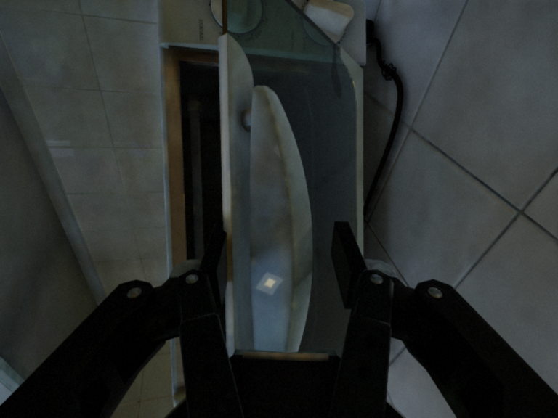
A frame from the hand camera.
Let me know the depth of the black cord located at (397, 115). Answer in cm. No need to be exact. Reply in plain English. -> The camera is 25 cm from the black cord located at (397, 115).
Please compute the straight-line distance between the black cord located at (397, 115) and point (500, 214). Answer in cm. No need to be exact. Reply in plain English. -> About 12 cm.
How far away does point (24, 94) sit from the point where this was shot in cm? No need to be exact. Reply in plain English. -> It's roughly 49 cm from the lens.
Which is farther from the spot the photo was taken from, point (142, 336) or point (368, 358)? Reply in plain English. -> Point (142, 336), it's more distant.
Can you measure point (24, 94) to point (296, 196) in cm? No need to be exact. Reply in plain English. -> Roughly 60 cm in a straight line.
